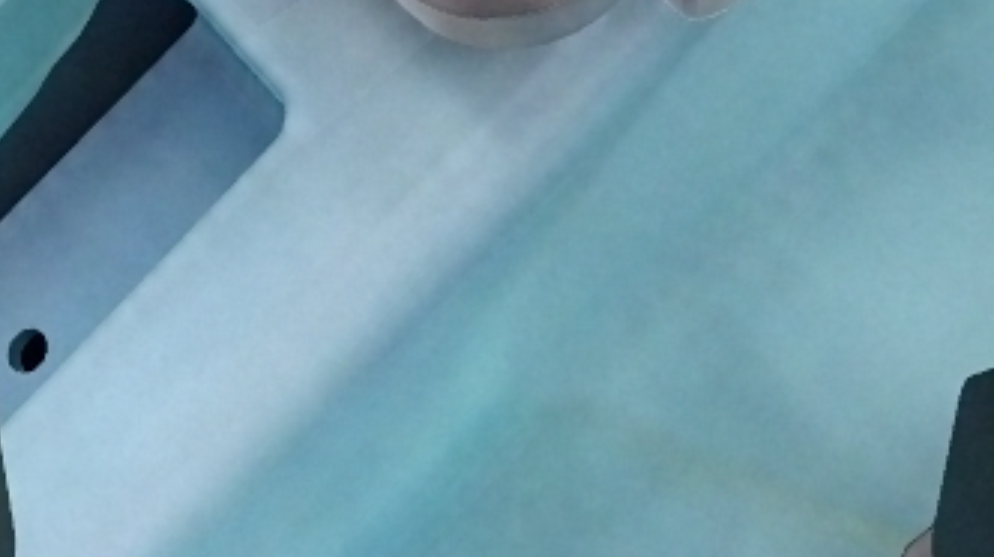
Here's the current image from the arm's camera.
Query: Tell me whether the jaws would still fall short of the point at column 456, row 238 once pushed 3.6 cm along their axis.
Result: Yes
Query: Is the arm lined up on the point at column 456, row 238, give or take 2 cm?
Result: No
